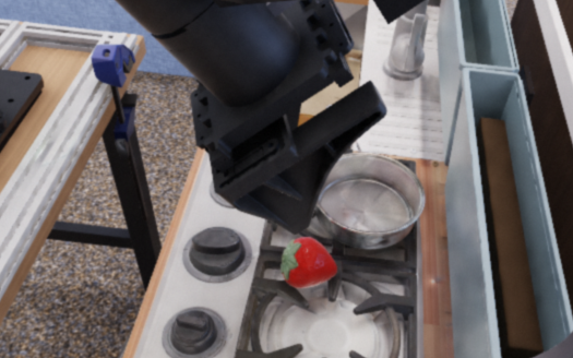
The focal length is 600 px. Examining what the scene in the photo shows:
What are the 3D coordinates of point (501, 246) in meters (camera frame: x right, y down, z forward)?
(0.136, 0.042, 0.368)

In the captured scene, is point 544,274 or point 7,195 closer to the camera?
point 544,274

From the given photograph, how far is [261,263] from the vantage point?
0.500 meters

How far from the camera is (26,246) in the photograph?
0.533 metres

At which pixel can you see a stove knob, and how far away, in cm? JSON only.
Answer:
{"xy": [199, 327], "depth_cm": 44.7}

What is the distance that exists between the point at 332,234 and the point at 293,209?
0.449ft

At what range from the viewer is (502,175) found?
41.3cm

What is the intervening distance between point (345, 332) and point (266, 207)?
0.494 ft

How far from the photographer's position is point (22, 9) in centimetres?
147.8

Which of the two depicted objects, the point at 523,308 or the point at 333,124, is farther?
the point at 523,308

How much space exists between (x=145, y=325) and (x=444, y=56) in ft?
1.269

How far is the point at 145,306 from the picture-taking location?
1.632 ft

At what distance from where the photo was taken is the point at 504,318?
333 mm

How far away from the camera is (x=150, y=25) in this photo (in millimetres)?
285

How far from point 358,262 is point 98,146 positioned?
103.5cm

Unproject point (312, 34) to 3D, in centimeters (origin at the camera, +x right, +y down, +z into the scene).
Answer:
(1.4, -7.7, 32.0)

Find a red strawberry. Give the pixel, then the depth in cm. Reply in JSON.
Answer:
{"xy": [297, 270], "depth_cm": 45.0}

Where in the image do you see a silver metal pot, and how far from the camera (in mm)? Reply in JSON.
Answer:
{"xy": [381, 214], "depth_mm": 527}

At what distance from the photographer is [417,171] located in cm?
61.3

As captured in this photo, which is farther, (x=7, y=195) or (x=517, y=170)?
(x=7, y=195)
